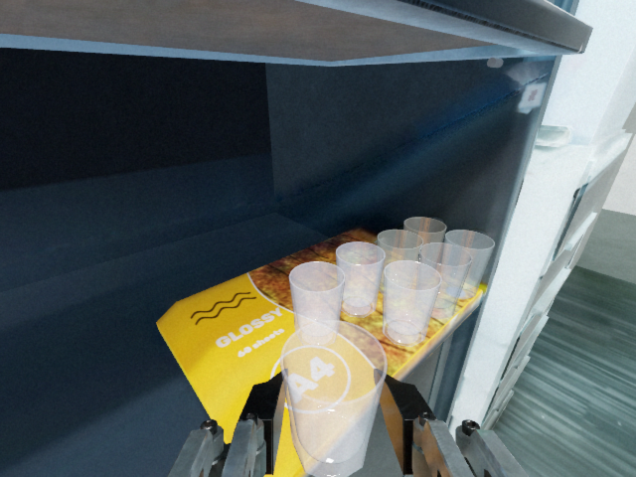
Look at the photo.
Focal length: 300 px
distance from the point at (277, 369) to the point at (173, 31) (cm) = 26.9
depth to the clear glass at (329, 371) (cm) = 17.8
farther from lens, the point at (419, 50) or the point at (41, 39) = point at (419, 50)
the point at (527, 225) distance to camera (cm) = 33.9
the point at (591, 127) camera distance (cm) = 28.9
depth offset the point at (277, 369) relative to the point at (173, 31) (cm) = 6.1
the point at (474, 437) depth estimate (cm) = 8.8
